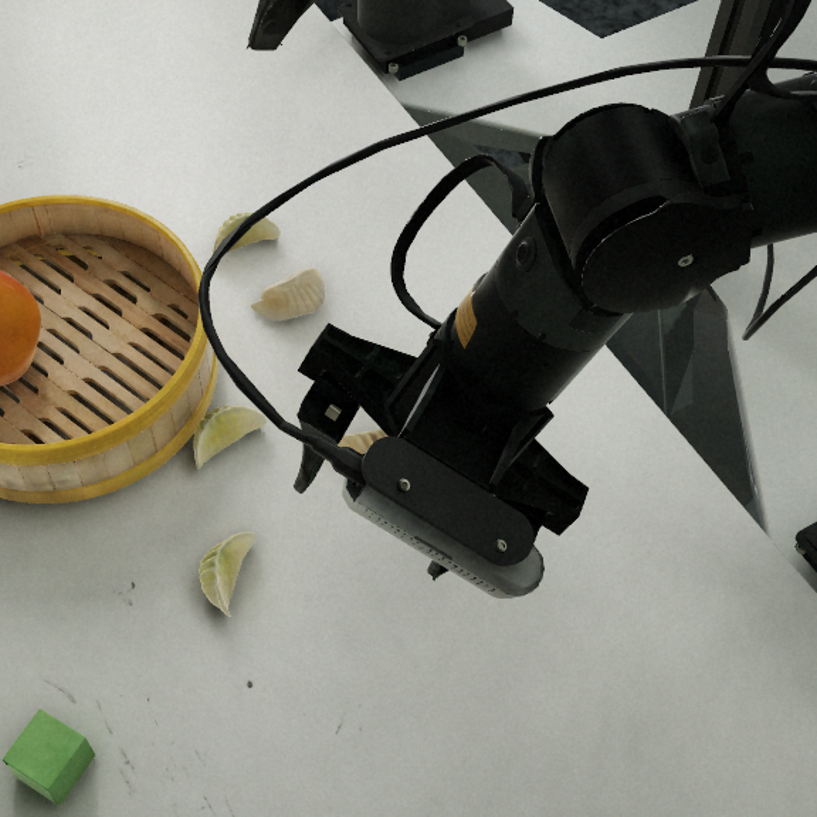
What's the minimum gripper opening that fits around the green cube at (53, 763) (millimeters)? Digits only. 44
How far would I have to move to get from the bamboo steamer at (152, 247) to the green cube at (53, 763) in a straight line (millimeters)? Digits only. 381
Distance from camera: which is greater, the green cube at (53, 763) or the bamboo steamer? bamboo steamer
